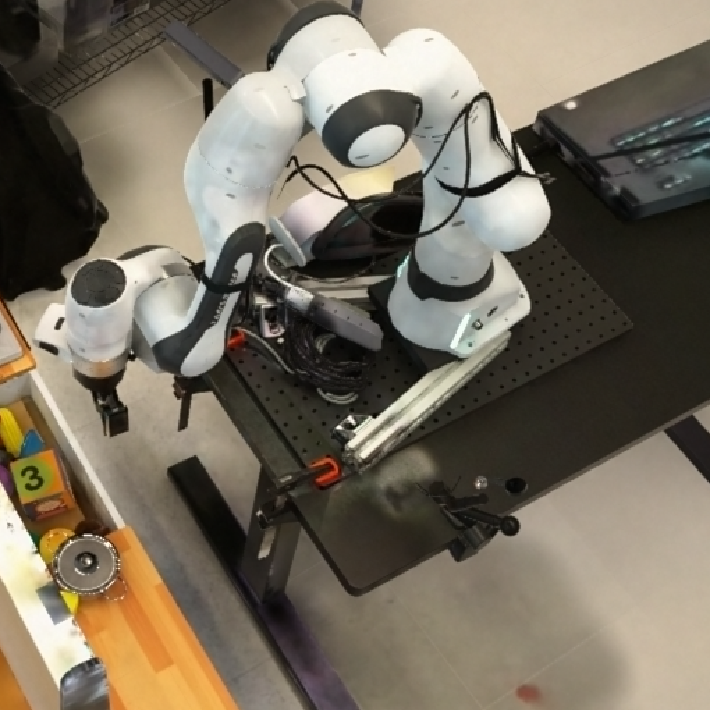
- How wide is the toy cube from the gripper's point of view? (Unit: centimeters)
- ~8 cm
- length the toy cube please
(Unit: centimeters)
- ~13 cm
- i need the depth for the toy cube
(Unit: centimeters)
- ~209 cm
